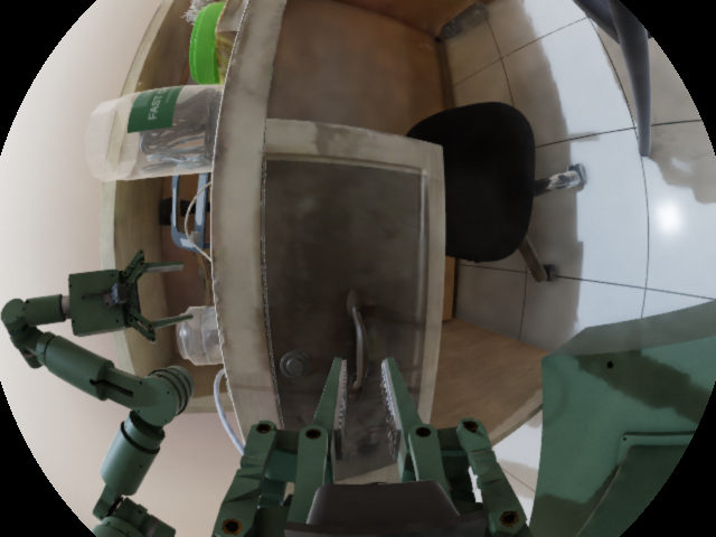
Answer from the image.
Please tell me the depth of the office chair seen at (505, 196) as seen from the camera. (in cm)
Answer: About 44.0 centimeters.
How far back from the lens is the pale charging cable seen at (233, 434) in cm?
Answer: Maybe 12.0 centimeters.
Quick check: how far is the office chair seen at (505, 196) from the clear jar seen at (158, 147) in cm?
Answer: I get 54.2 centimeters.
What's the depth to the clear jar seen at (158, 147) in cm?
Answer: Around 15.8 centimeters.
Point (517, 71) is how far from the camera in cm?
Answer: I'd say 60.0 centimeters.
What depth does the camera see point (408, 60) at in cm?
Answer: Close to 83.2 centimeters.
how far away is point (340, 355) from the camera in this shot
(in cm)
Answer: Looks like 20.6 centimeters.
